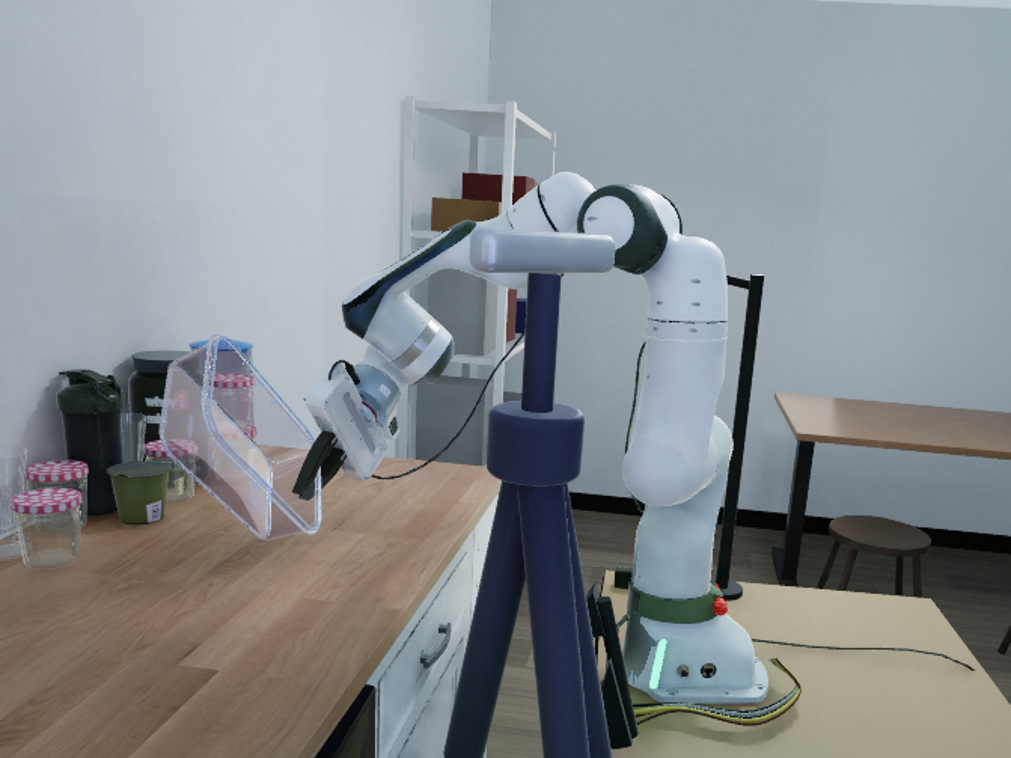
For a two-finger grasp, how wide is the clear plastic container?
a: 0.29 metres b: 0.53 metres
a
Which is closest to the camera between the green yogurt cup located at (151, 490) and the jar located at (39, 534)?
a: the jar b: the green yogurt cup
a
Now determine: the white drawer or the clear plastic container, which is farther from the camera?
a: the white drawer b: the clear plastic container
a
